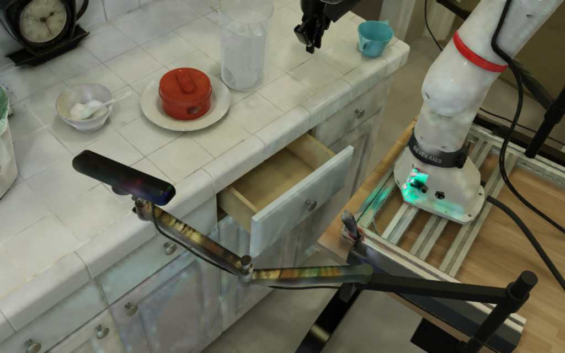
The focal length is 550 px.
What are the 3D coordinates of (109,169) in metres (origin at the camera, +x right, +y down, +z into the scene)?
(-0.274, -0.011, 0.868)

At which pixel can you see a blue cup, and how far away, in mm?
(369, 31), 1520 mm

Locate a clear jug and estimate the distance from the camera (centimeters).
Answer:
[240, 72], 132.5 centimeters

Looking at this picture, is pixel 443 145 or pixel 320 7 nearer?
pixel 443 145

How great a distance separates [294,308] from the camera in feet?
6.62

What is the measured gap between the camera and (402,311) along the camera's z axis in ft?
6.69

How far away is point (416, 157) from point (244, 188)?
1.465ft

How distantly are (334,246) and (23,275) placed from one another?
0.64m

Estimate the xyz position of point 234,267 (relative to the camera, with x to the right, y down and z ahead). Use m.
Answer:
(-0.078, 0.150, 0.899)

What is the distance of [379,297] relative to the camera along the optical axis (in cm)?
207.1

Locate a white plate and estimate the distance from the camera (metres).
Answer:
[214, 114], 1.280 metres

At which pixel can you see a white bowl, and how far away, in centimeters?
(64, 100), 124.3 centimeters

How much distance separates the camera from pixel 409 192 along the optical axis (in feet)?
4.20

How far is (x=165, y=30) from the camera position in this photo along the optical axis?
59.57 inches

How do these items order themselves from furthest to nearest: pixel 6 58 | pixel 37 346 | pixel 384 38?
pixel 384 38 → pixel 6 58 → pixel 37 346

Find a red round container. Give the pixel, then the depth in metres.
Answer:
(195,89), 1.258 metres

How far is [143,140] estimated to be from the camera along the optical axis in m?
1.24

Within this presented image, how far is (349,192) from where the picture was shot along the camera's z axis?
1931 millimetres

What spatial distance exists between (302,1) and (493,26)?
1.583 ft

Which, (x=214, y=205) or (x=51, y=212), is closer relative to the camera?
(x=51, y=212)

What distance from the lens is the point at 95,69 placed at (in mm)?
1385

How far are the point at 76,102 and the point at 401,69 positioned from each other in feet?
6.85
